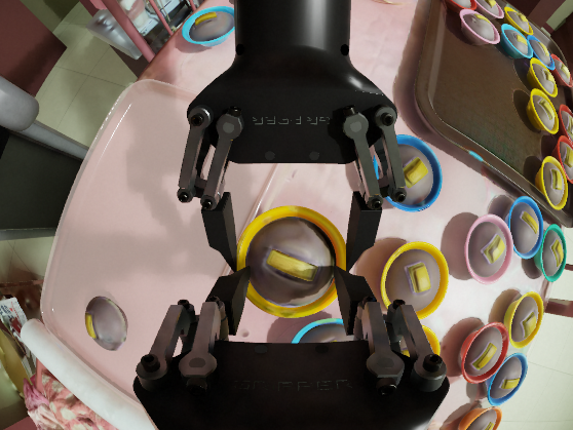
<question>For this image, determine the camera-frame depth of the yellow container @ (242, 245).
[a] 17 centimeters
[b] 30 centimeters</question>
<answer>[a]</answer>
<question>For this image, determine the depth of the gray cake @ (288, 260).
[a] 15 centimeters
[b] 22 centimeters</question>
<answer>[a]</answer>
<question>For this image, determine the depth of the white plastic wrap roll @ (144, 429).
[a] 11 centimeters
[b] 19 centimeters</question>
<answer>[b]</answer>
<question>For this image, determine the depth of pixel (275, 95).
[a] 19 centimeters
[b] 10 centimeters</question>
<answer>[b]</answer>
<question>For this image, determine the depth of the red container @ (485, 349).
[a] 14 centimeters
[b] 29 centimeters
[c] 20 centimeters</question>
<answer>[c]</answer>
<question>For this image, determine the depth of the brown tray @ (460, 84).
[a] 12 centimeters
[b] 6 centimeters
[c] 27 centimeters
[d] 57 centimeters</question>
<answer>[c]</answer>
